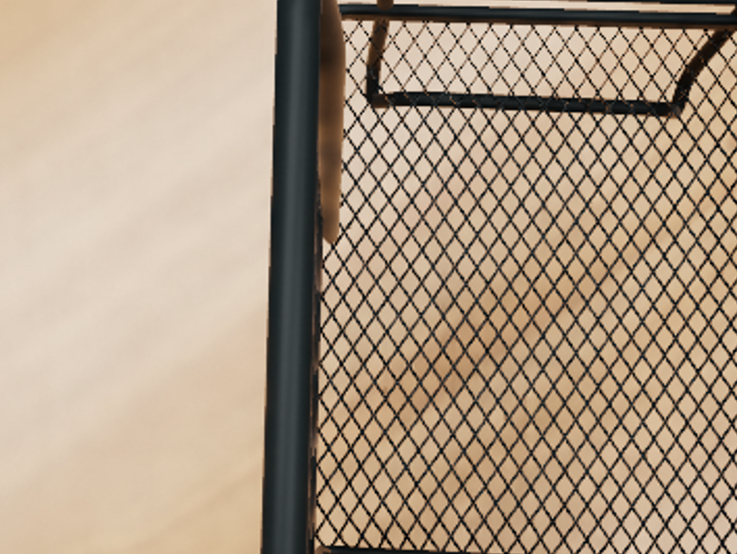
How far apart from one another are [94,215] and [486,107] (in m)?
0.12

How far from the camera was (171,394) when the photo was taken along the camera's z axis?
26.7 centimetres

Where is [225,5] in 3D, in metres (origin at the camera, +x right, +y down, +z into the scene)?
(-0.038, -0.072, 0.282)

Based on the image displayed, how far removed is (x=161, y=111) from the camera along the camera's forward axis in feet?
0.91

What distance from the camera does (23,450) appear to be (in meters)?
0.27

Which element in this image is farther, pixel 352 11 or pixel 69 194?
pixel 69 194

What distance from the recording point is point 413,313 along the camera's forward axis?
0.27 metres

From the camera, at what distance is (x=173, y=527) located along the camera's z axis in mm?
262

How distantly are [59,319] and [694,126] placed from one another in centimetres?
17.1

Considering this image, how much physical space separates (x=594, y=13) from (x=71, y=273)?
0.15m

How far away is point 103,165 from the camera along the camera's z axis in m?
0.28

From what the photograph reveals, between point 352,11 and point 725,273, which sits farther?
point 725,273

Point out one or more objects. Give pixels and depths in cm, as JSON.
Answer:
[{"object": "black wire basket", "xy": [298, 192], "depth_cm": 6.4}]

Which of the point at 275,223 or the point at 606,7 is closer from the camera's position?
the point at 275,223

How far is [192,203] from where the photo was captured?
0.27 metres

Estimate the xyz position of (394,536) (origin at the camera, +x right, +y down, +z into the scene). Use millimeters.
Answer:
(6, 64, 262)

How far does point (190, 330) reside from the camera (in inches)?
10.60
